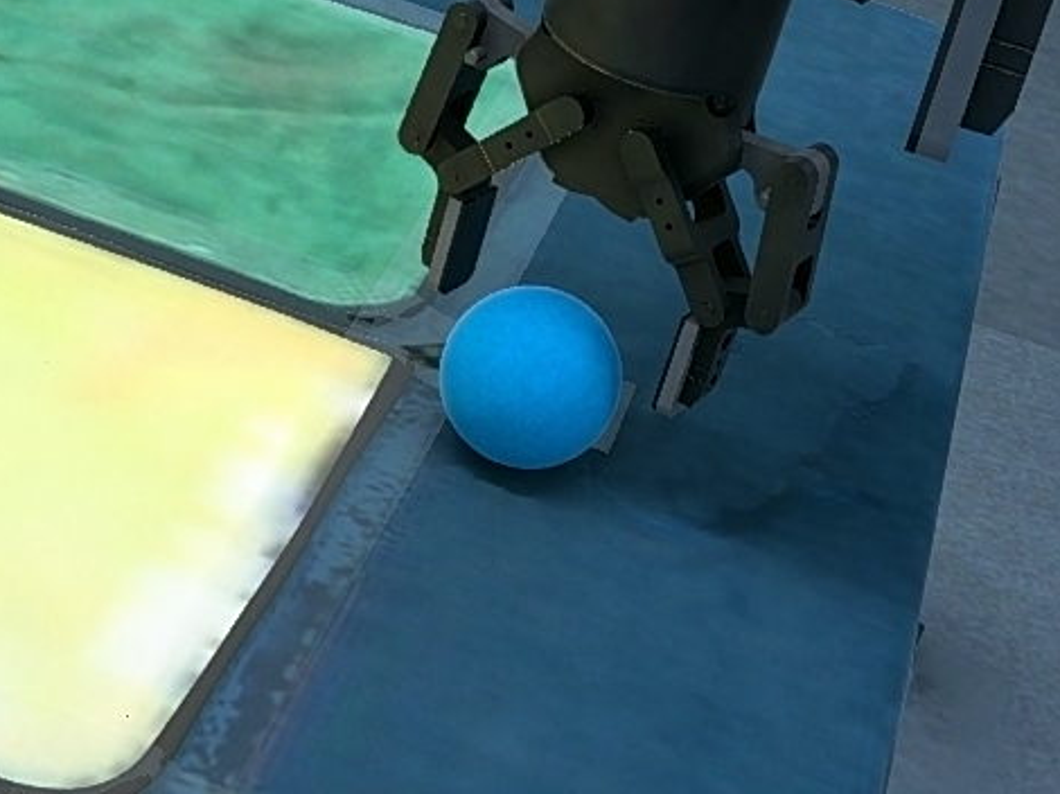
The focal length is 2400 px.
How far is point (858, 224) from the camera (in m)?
1.060
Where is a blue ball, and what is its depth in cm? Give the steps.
Location: (549, 398)
Edges: (440, 377), (621, 377)
Apparent span = 621 - 440 = 181 px
True span ≈ 6.1 cm
Distance from the camera = focal length × true span / apparent span = 2400 × 6.1 / 181 = 80.9 cm
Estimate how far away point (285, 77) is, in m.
1.038
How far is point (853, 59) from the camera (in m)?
1.233
